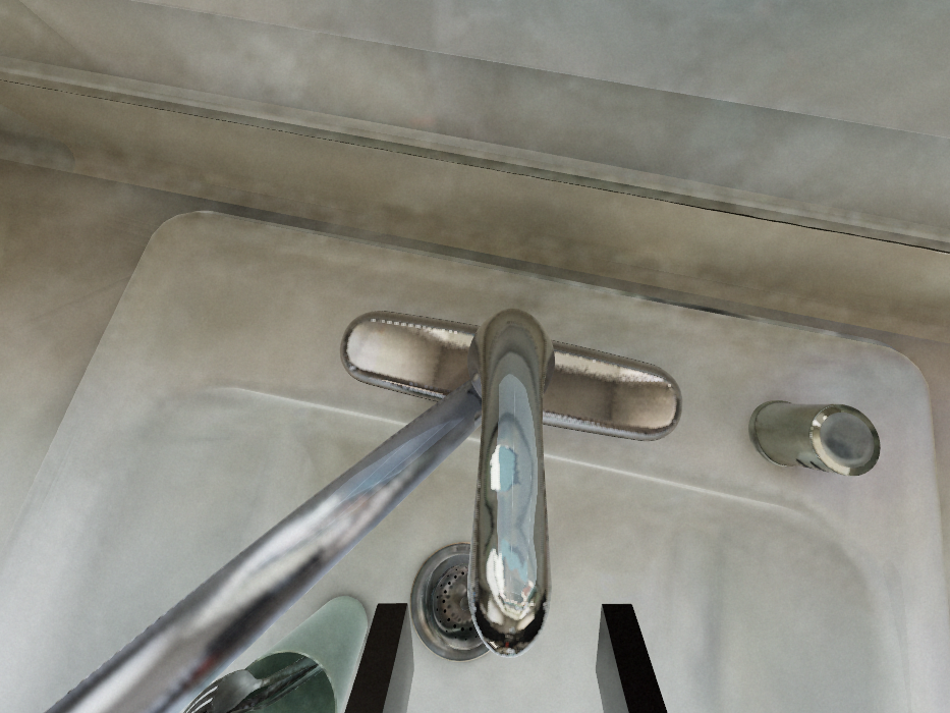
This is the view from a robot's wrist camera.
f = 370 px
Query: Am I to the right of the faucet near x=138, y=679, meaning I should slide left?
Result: yes
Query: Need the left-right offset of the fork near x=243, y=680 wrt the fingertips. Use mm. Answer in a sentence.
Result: I need to move sideways to line up with the fork near x=243, y=680, and the move is 201 mm left.
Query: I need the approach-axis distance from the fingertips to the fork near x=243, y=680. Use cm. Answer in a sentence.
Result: Only counting the approach direction, the fork near x=243, y=680 is forward of the fingertip plane by 13.4 cm.
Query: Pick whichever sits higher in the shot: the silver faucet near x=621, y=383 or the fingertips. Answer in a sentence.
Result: In the shot, the silver faucet near x=621, y=383 appears higher than the fingertips.
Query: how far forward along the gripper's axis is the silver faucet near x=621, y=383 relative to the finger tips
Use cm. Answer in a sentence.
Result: The silver faucet near x=621, y=383 lies ahead of the gripper tips, along the gripper axis, by 17.6 cm.
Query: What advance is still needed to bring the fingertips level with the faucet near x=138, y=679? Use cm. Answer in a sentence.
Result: The fingertips would come level with the faucet near x=138, y=679 after a forward move of 1.7 cm.
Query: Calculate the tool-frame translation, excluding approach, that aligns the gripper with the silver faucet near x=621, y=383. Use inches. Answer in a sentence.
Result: In the gripper frame, pointing the fingers straight at the silver faucet near x=621, y=383 calls for a shift of 3.3 in right and 0.9 in down.
